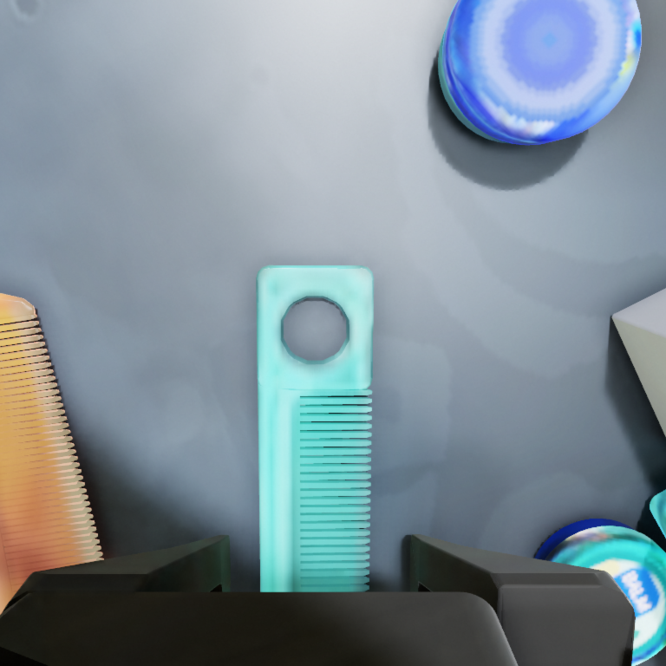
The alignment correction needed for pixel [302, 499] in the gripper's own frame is 0.005 m left and 0.014 m up.
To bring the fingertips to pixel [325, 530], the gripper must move 0.001 m right, 0.005 m up and 0.006 m forward.
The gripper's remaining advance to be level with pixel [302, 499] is 0.006 m.
